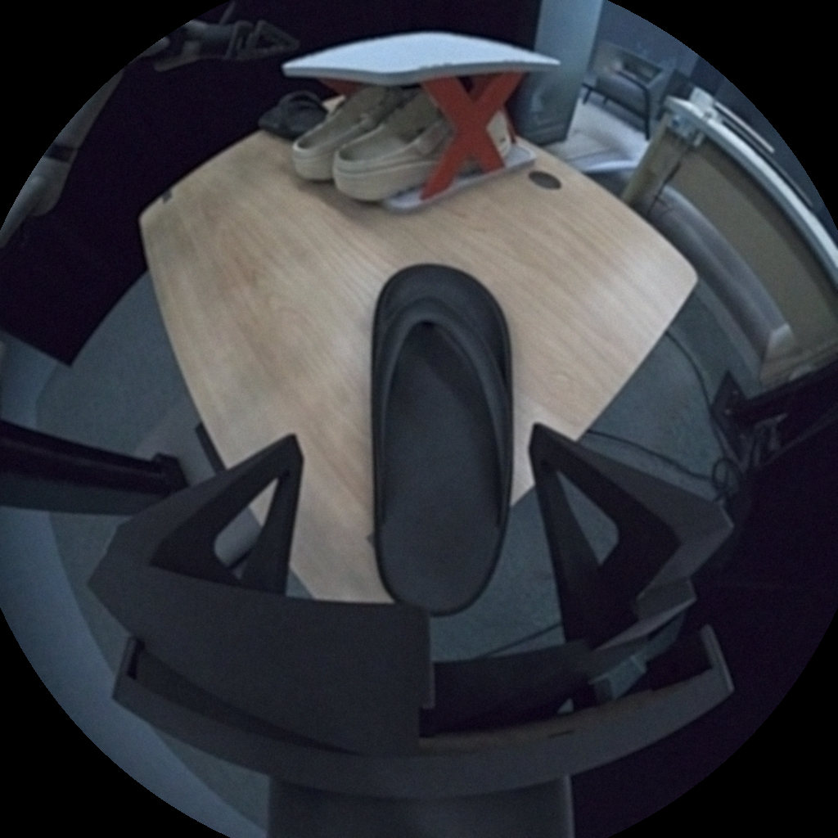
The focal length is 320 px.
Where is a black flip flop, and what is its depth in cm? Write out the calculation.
Pixel: (445, 486)
Opposite edges: (371, 440), (513, 440)
Span in pixels = 513 − 371 = 142 px
Real span ≈ 9.1 cm
Depth = focal length × real span ÷ span in pixels = 320 × 9.1 ÷ 142 = 20.5 cm
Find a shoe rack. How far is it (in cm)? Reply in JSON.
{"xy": [410, 60], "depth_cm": 15.5}
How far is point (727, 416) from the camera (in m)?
0.85
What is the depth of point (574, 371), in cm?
25.7
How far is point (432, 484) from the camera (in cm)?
21.6
